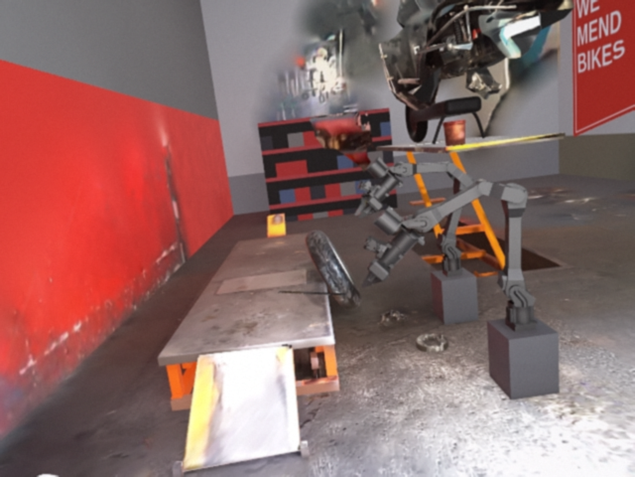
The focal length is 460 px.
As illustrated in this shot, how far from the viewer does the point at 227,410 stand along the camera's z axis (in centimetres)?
125.7

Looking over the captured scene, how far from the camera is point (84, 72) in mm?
2251

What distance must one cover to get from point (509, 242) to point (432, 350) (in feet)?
1.769

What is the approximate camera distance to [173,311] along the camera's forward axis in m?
2.410

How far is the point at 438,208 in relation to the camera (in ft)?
4.169

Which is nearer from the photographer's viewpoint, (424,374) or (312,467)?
(312,467)

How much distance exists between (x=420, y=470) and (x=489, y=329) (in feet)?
1.622

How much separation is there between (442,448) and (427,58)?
2.070 metres

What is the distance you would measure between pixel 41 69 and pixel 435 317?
1.914 meters

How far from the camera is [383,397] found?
138.1cm

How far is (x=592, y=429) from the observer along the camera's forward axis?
3.718 feet

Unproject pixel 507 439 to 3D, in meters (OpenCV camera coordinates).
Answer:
(0.470, 0.497, 1.135)

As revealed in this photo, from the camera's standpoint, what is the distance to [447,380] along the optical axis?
4.710 feet

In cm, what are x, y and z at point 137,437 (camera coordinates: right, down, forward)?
(-52.3, 57.7, 133.2)

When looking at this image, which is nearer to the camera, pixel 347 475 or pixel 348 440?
pixel 347 475

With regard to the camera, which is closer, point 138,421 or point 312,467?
point 312,467

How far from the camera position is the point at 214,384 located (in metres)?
1.322
